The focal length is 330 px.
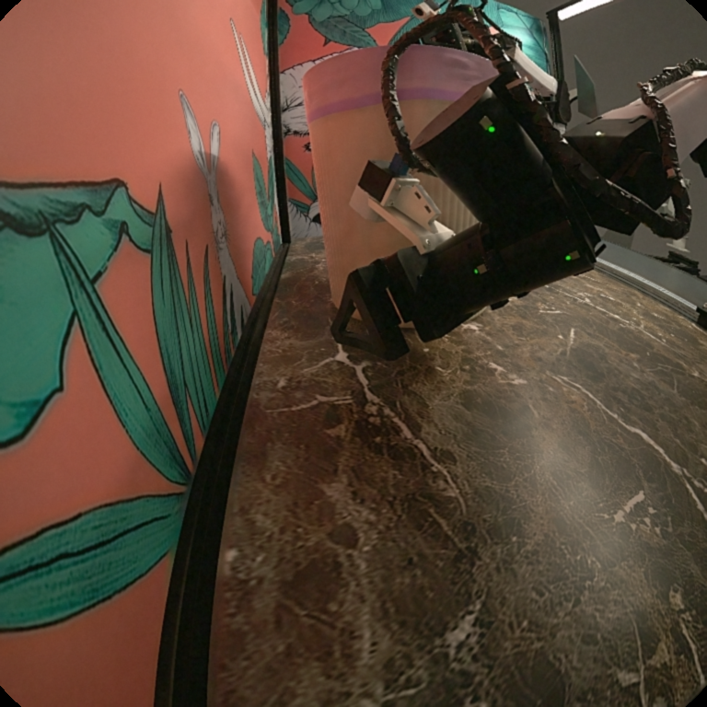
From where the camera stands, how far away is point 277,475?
19.6cm

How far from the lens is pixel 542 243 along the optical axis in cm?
16.0

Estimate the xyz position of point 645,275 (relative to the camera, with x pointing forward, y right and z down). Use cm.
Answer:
(60.3, 74.1, -19.7)

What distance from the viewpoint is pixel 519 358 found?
0.31 meters

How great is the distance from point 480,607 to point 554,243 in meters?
0.19

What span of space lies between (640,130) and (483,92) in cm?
11.2

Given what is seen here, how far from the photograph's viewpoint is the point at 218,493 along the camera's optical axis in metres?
0.21

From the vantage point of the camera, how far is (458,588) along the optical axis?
0.13 meters

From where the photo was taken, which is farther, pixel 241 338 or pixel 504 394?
pixel 241 338

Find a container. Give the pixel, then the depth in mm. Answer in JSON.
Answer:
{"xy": [347, 85], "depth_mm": 245}

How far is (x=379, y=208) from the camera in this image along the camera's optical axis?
0.789 feet

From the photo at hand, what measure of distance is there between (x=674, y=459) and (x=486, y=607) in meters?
0.20

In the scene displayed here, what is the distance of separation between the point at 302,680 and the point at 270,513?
0.315 ft

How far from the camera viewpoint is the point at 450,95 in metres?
0.23

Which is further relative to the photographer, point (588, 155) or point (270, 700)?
point (588, 155)

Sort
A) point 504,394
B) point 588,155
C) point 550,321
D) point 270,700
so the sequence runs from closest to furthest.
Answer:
point 270,700 < point 588,155 < point 504,394 < point 550,321

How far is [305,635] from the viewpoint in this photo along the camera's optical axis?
0.11 metres

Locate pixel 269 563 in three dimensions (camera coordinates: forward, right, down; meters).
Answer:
(0.142, -0.043, 0.106)
